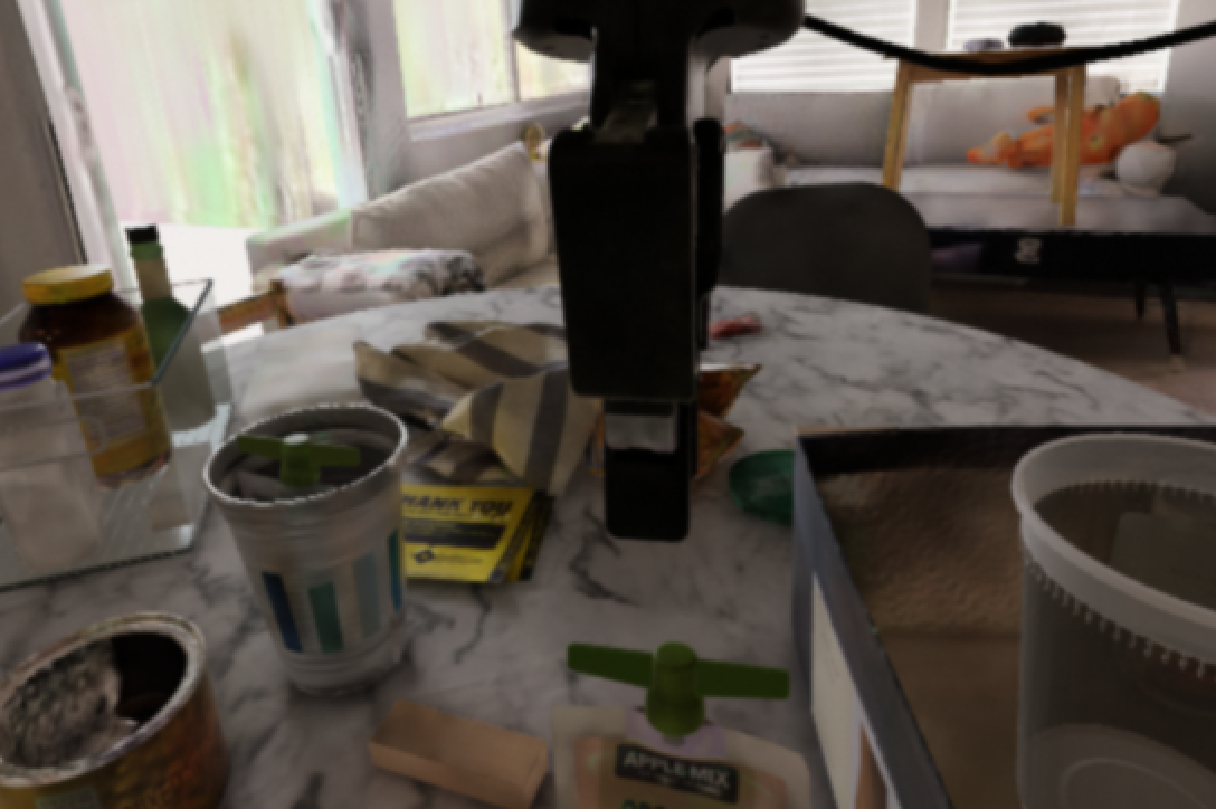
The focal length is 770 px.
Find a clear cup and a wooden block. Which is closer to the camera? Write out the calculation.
Clear cup: pixel (1190, 698), depth ≈ 22.5 cm
Wooden block: pixel (441, 745), depth ≈ 33.3 cm
Comparison: 22.5 < 33.3
Answer: clear cup
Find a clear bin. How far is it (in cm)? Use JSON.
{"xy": [103, 526], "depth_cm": 48.1}
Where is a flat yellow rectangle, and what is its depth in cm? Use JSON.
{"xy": [466, 537], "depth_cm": 49.7}
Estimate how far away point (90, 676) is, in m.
0.341
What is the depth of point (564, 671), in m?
0.388
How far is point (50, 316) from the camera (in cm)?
54.0
